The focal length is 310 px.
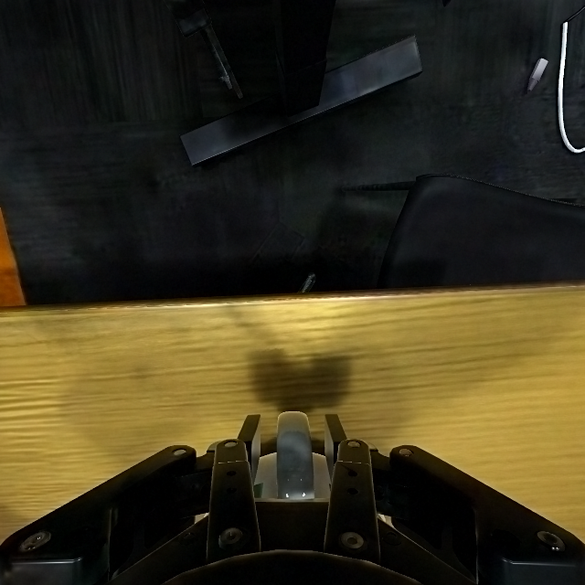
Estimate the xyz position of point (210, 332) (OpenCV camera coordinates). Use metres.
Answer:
(-0.052, 0.025, 0.197)

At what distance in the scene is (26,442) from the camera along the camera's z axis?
215 millimetres

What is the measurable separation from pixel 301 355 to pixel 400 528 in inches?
4.13

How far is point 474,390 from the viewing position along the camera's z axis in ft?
0.671

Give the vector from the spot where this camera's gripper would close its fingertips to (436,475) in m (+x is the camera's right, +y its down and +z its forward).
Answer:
(0.047, -0.016, -0.067)

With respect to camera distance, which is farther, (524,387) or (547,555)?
(524,387)

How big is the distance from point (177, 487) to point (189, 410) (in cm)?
10.3

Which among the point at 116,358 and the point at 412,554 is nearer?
the point at 412,554

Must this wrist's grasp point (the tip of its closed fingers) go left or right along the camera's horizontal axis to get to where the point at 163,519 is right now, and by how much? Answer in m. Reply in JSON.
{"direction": "left", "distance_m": 0.047}

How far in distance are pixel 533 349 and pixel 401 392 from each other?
0.088 metres

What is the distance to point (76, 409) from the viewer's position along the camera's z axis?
20.9cm

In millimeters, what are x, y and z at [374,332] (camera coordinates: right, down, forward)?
(52, 25, 196)

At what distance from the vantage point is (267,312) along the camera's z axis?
0.194 meters

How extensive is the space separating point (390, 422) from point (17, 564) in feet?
0.633

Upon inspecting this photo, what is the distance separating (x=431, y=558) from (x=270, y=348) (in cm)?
13.9

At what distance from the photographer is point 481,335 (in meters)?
0.196

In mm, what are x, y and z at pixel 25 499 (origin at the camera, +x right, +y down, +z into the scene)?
(-195, 151, 225)

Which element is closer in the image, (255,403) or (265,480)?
(265,480)

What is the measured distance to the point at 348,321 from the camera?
7.67 inches

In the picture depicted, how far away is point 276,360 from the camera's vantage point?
7.90 inches

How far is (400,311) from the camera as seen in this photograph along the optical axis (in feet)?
0.634

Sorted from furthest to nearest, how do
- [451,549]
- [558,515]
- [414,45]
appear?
[414,45]
[558,515]
[451,549]

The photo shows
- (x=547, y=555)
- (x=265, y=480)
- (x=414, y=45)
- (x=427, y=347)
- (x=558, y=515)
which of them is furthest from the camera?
(x=414, y=45)

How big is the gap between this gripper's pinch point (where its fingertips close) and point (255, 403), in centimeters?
4.7

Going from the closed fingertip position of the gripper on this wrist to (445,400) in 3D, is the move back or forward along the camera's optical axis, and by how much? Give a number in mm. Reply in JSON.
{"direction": "forward", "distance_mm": 39}

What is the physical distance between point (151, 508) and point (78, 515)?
3.2cm

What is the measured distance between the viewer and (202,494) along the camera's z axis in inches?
4.53
